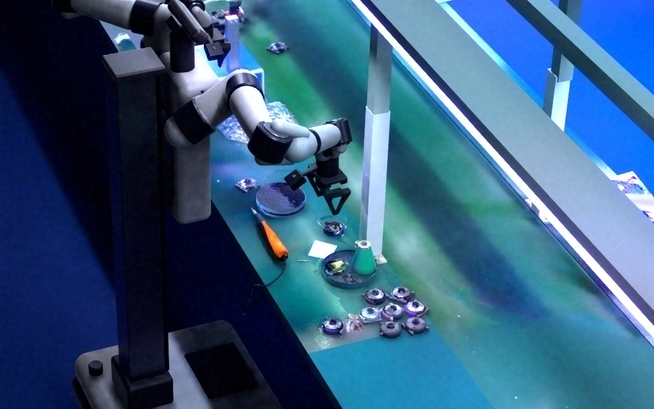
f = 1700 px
Distance (the white upright post at pixel (x=379, y=142), the dark round tray at pixel (x=352, y=279)) ... 0.3 metres
real distance the round dish at pixel (x=290, y=201) to the surface at (x=73, y=308) ... 1.1 metres
measured distance the surface at (x=132, y=88) to the white paper note at pixel (x=323, y=250) ... 0.6 metres
est. distance the surface at (x=552, y=4) to the surface at (x=105, y=382) ... 2.0 metres
the surface at (x=514, y=251) observed depth ... 4.3 metres
the white upright post at pixel (x=379, y=142) camera distance ... 4.1 metres
the surface at (x=126, y=285) depth from viewpoint ... 4.3 metres
